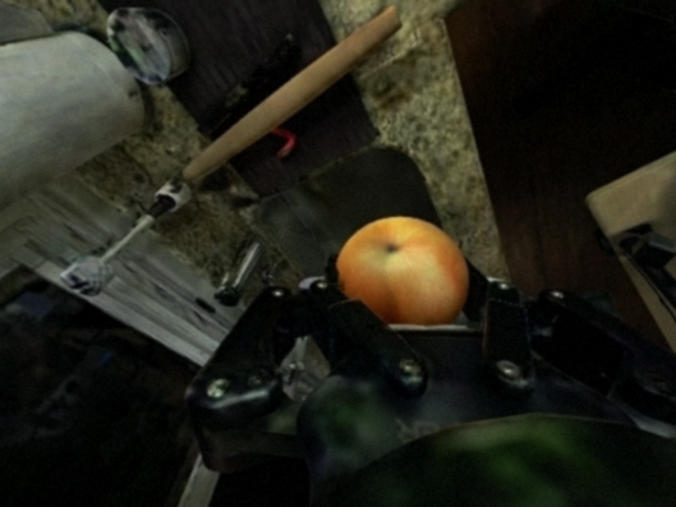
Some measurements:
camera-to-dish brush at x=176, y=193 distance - 59cm
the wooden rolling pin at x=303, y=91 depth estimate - 40cm
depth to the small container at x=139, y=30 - 36cm
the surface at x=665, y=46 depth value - 76cm
